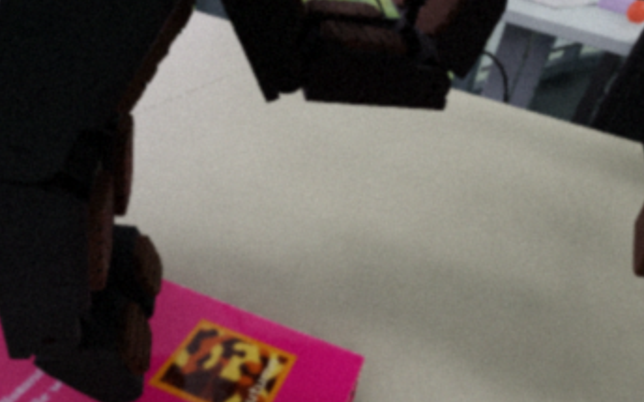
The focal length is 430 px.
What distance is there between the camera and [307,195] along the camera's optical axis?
29.6 centimetres

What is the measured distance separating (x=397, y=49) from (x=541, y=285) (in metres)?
0.184

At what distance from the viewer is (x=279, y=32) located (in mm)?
121

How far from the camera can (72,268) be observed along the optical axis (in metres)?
0.088

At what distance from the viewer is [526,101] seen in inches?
58.62

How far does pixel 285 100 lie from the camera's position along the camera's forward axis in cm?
41.8

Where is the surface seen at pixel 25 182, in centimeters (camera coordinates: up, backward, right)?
(0.3, -7.7, -4.8)

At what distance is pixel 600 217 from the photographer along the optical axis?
0.308m

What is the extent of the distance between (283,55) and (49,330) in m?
0.088

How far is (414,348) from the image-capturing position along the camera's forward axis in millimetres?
200

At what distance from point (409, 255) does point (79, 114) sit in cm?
21.0

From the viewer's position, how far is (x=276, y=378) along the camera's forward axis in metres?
0.151

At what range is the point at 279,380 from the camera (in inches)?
5.92

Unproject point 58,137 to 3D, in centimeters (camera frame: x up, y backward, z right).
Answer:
(1.0, -7.4, -4.1)

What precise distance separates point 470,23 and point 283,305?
0.151 metres

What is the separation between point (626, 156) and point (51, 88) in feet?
1.552

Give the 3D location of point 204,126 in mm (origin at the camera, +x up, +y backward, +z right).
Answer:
(57, -360, -90)
